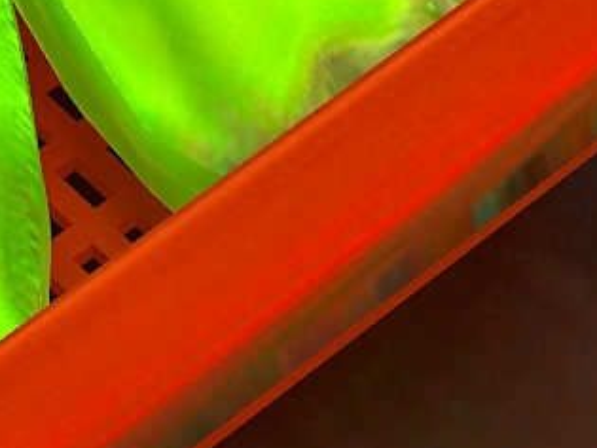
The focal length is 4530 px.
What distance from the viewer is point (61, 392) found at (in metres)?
0.44

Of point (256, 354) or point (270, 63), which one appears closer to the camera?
point (256, 354)

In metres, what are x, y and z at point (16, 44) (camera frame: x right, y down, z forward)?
(-0.034, -0.022, 0.547)

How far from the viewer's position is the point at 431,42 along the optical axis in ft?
1.52

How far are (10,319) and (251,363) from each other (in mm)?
78

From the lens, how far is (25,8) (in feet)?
1.87

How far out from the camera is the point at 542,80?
0.46m

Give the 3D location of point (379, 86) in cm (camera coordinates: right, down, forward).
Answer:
(0.8, -1.4, 46.1)

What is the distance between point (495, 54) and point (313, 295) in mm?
35

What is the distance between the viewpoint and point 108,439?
0.44 m

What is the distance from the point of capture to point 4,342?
44.3 centimetres

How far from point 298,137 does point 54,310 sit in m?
0.03

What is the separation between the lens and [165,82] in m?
0.54

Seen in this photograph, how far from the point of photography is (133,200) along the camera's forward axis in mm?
575

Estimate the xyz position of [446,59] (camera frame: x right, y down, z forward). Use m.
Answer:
(0.015, -0.017, 0.463)

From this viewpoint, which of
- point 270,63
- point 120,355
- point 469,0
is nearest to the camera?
point 120,355

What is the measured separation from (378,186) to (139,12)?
0.319ft

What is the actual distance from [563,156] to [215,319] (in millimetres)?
42

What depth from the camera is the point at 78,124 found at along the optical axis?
581 mm

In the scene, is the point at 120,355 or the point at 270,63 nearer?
the point at 120,355

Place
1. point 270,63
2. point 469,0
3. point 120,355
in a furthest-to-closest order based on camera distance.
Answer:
point 270,63
point 469,0
point 120,355

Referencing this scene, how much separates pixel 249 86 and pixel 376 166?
83mm
